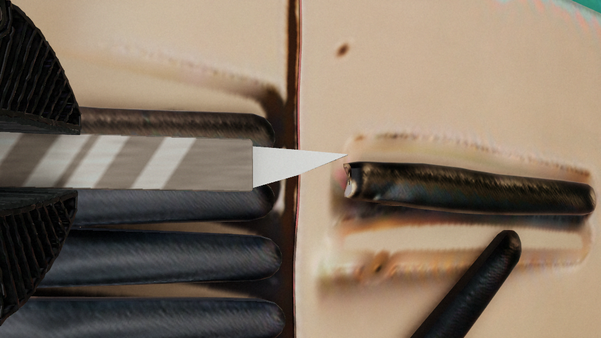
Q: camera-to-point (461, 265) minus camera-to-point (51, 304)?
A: About 152mm.
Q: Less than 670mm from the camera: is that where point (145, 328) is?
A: Yep.
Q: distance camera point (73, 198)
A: About 187mm.
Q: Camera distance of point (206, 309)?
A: About 312mm.
